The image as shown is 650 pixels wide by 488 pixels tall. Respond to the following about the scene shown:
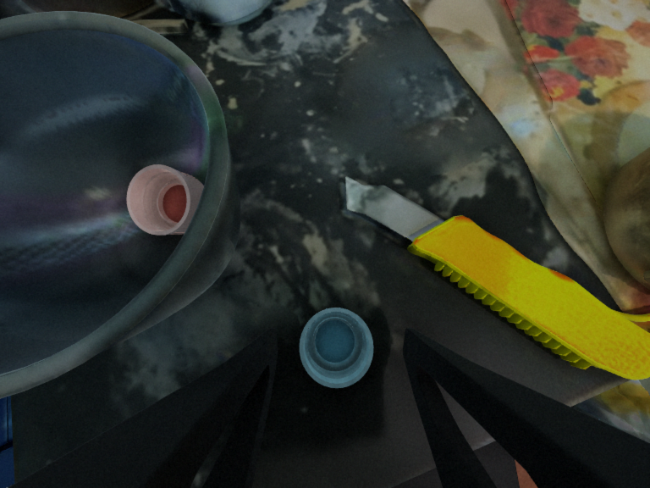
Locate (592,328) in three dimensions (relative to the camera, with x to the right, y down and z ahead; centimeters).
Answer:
(12.0, 3.8, 10.1)

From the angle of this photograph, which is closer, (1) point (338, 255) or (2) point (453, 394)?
(2) point (453, 394)

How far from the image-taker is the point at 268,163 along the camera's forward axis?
13.4 centimetres

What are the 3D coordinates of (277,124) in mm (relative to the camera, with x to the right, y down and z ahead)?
(-30, -75, 141)

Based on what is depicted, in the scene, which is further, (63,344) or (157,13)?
(157,13)

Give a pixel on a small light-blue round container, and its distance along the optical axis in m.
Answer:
[345,359], 0.105 m

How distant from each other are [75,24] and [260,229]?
9.2 centimetres

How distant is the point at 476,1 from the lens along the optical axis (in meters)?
0.167

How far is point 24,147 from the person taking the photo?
89mm

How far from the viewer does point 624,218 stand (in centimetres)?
11.3

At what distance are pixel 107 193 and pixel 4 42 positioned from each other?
0.191ft

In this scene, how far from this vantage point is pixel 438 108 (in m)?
0.145

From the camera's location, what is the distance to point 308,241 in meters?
0.123

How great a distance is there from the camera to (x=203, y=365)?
0.108m

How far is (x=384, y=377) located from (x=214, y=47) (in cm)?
23.3

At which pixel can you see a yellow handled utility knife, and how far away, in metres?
(545, 304), 0.103 metres

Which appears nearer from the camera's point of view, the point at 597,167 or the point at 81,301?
the point at 81,301

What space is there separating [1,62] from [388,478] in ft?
0.697

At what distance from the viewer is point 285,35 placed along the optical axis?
0.523 feet
